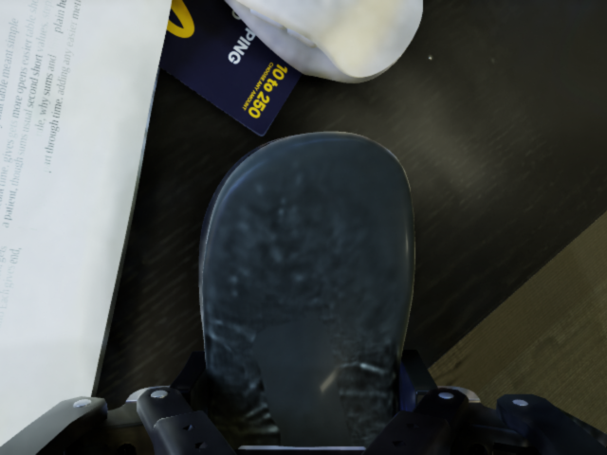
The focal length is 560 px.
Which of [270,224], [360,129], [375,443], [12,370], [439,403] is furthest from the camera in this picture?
[360,129]

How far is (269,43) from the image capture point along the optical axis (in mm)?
206

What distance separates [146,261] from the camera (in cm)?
21.2

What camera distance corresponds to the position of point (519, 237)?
28.0 centimetres

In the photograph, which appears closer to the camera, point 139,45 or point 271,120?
point 139,45

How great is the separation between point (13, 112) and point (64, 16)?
3.6 cm

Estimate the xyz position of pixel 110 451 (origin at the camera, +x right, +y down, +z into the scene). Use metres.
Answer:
(-0.050, 0.058, 0.146)

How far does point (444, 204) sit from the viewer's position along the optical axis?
0.260 metres

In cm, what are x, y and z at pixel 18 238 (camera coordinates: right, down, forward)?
(-9.7, 0.4, 19.2)

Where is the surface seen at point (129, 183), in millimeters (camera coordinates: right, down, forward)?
(-63, -16, 203)

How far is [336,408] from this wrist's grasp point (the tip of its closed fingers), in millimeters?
27

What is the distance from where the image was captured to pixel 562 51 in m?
0.276

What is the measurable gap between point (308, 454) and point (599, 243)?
54.72 inches

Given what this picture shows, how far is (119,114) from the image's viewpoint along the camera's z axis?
0.199m

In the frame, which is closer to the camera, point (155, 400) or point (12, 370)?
point (155, 400)

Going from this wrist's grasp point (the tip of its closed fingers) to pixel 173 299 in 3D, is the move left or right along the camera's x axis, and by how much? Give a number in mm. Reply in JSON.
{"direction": "left", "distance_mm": 51}

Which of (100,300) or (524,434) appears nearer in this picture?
(524,434)

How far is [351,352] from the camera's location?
178 mm

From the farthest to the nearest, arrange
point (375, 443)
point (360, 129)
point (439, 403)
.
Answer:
1. point (360, 129)
2. point (439, 403)
3. point (375, 443)

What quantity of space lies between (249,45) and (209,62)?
0.056 ft

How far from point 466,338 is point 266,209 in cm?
112.2

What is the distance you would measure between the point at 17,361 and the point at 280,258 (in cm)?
10.1

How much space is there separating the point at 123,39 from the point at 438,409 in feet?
0.511

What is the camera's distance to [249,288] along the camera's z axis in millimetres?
176

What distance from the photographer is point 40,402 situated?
0.200 metres

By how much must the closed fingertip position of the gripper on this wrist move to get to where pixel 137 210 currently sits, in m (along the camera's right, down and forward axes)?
(-0.062, -0.059, 0.004)

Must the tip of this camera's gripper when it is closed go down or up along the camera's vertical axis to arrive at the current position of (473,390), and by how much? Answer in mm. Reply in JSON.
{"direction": "down", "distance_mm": 305}
